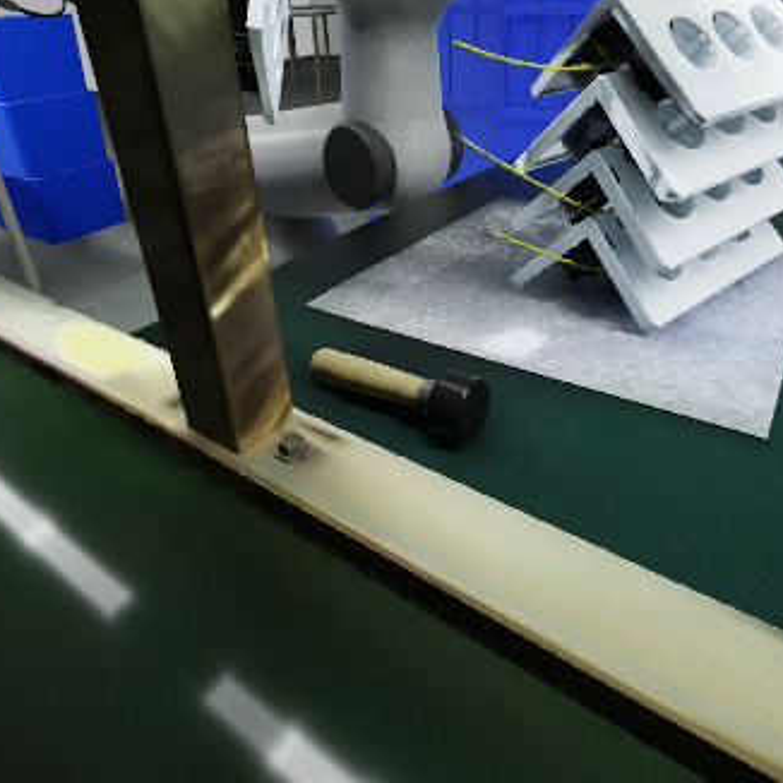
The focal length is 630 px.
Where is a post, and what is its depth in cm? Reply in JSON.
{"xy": [188, 56], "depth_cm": 22.0}
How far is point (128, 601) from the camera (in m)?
0.24
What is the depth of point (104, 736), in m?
0.20
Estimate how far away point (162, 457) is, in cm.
32.0
